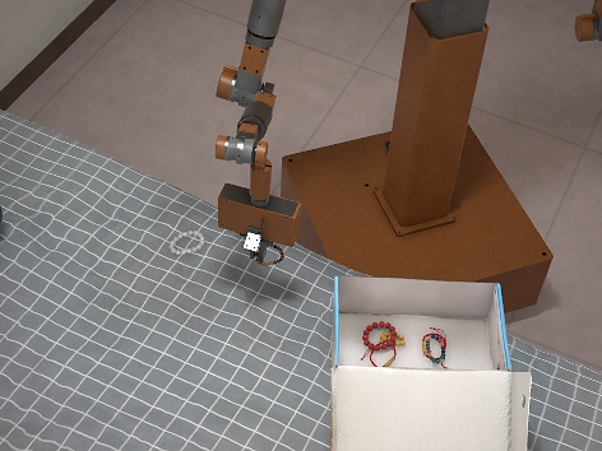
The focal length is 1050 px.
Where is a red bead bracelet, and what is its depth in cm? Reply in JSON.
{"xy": [390, 328], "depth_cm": 219.5}
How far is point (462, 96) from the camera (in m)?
2.42
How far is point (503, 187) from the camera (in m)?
2.87
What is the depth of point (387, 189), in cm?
275.9
